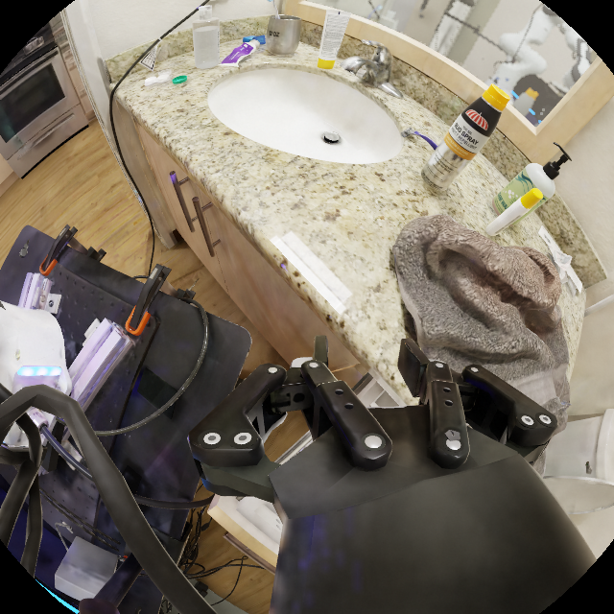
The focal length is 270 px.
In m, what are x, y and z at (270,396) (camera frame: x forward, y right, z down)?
(0.113, -0.016, 0.040)

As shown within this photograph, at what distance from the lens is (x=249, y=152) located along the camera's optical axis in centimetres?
32.3

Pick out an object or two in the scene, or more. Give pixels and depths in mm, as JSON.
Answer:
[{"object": "white tube", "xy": [331, 42], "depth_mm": 384}, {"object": "insect repellent spray can", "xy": [453, 157], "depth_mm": 293}, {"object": "translucent bottle", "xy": [205, 55], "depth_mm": 362}, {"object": "faucet", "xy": [380, 78], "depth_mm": 431}, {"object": "metal cup", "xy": [284, 36], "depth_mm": 398}]

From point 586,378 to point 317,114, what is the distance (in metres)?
1.158

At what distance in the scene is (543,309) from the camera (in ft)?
0.719

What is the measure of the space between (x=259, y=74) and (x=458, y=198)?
0.545 m

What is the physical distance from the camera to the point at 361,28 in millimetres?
386

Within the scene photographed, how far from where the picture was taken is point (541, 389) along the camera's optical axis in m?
0.211

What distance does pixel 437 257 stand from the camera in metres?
0.270

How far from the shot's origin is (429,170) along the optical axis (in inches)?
13.39

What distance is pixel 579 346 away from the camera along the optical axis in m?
0.484

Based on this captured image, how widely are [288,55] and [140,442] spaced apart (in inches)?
34.70

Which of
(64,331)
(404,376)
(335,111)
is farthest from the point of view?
(335,111)

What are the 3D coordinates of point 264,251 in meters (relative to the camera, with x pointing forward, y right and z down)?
(0.292, -0.048, -0.062)

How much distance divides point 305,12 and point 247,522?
1118 millimetres

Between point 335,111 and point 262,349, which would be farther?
point 262,349

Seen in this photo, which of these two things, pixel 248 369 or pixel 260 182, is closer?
pixel 260 182

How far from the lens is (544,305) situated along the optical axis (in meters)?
0.216
